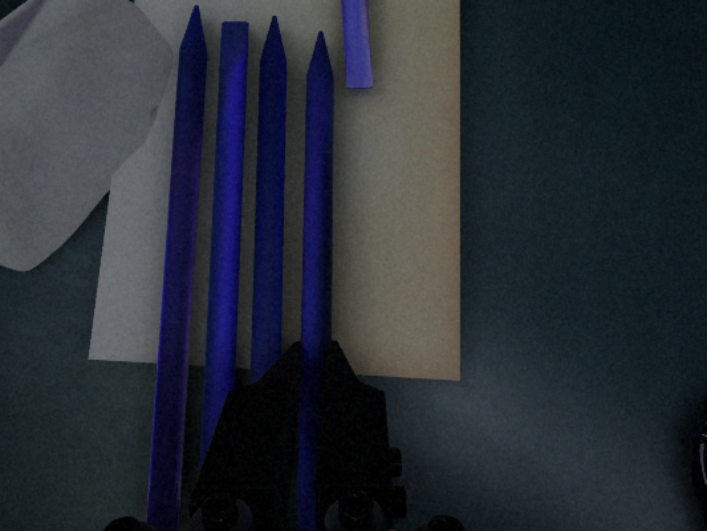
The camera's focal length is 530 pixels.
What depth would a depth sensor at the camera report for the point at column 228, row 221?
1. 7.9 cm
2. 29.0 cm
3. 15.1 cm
3. 15.1 cm
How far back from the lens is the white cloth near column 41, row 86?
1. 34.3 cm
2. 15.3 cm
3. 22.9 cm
2. 15.3 cm
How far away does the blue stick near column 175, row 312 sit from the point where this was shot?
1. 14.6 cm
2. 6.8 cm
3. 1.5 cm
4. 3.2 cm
1. 14.6 cm
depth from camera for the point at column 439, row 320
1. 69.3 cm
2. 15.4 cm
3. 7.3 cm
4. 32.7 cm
2. 15.4 cm
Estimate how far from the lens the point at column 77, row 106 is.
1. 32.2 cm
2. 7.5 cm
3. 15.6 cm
3. 15.6 cm
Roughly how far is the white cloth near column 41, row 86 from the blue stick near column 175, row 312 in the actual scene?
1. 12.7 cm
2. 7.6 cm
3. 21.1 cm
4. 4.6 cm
2. 7.6 cm
